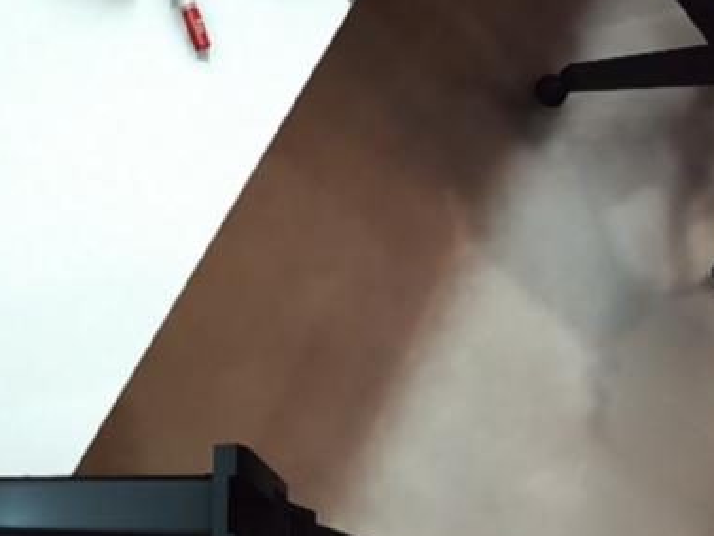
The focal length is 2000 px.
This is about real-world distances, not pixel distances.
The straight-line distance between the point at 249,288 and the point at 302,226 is 0.4 ft.
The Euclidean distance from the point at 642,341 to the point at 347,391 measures 1.7 ft.
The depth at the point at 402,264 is 9.0 ft.
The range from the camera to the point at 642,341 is 9.5 ft.
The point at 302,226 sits 8.8 ft from the camera.
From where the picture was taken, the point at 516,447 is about 8.9 ft away.
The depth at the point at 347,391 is 8.6 ft.
